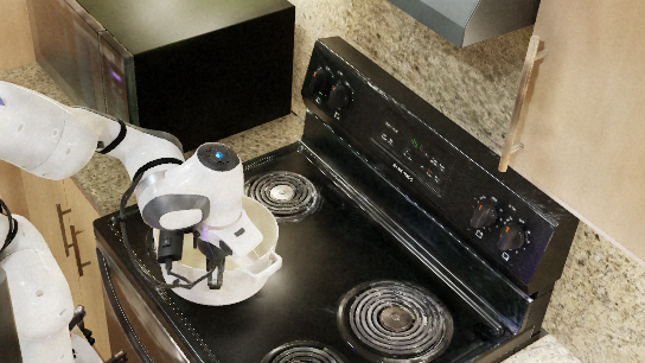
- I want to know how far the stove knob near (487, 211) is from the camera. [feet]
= 5.7
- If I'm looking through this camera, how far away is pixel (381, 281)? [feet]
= 6.3
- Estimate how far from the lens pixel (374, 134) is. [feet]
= 6.5
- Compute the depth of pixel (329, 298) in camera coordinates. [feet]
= 6.1
